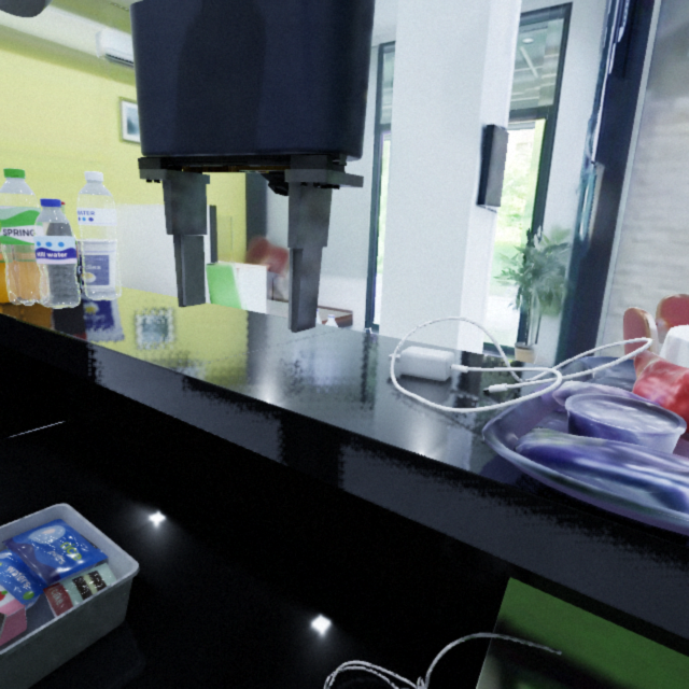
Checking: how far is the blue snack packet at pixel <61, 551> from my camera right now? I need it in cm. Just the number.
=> 72
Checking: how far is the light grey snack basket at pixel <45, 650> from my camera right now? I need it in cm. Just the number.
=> 58
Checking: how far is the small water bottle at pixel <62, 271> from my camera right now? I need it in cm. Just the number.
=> 81
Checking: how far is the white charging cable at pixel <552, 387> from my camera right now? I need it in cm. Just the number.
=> 40
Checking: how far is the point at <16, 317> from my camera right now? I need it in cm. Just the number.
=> 75
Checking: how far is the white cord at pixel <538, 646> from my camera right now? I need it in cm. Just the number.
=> 43
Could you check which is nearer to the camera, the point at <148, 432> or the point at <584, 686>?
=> point at <584, 686>
